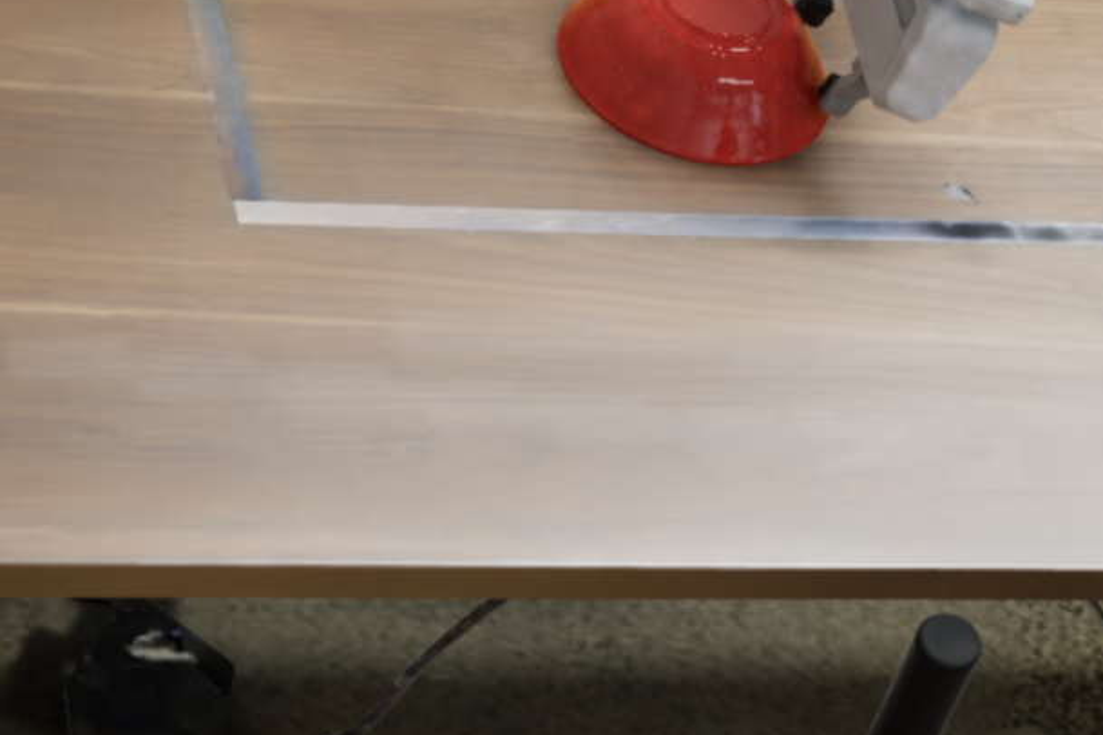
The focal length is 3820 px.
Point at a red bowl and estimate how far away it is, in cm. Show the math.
Location: (676, 76)
Edge pixels: (599, 117), (800, 17)
Size in the image = sqrt((800 - 599)**2 + (117 - 17)**2) = 225 px
Physical size ~ 13.4 cm
Distance = focal length * physical size / size in the image = 3820 * 13.4 / 225 = 227.5 cm
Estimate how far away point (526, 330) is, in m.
2.024
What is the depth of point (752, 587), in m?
1.961
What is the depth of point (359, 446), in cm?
192.7
